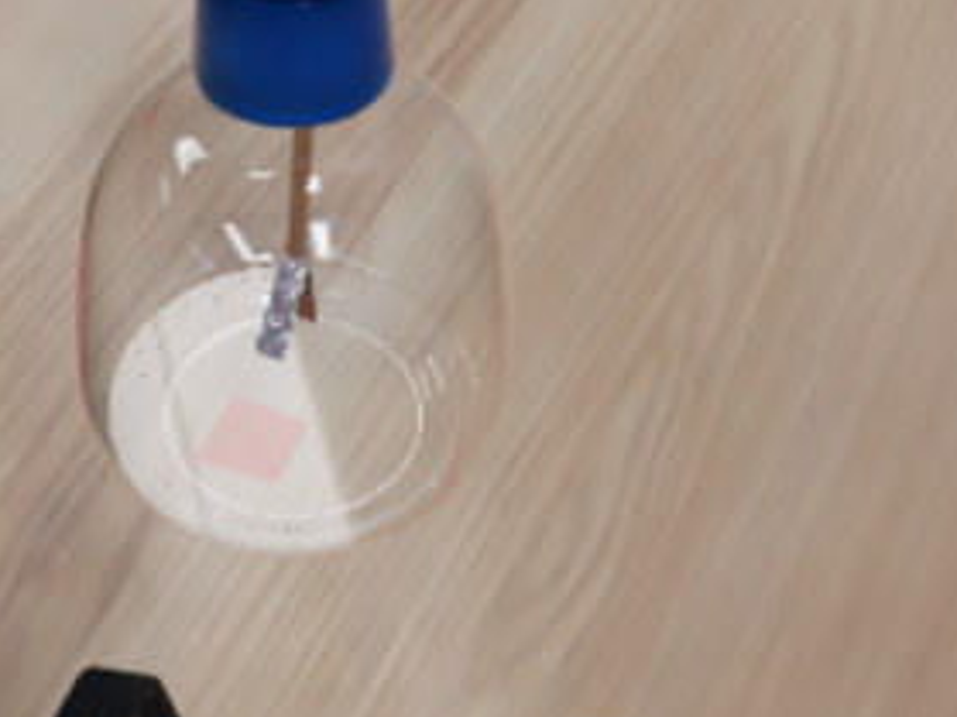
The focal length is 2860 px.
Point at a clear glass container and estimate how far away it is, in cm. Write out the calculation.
Location: (269, 403)
Endpoints: (75, 307), (513, 307)
Apparent span = 513 - 75 = 438 px
Physical span ≈ 9.2 cm
Depth = focal length * physical span / apparent span = 2860 * 9.2 / 438 = 60.1 cm
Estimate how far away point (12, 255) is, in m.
0.681
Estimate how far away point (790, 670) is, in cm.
60.2
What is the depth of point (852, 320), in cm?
67.5
